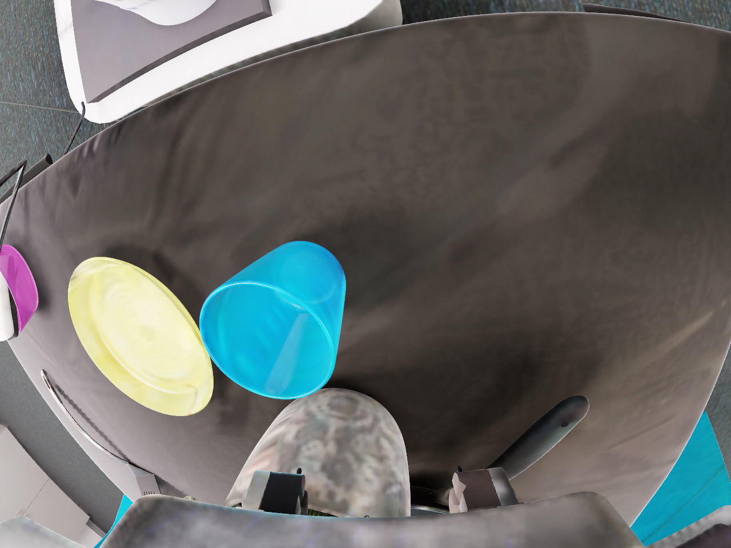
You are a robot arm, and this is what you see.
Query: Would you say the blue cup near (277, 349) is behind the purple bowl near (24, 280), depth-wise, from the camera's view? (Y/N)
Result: N
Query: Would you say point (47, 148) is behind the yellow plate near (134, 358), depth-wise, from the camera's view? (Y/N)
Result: Y
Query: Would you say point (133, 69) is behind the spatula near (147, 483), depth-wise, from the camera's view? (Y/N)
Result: N
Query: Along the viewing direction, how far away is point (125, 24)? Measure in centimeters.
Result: 28.6
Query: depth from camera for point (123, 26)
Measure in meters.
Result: 0.287
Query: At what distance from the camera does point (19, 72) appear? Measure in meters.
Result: 0.724
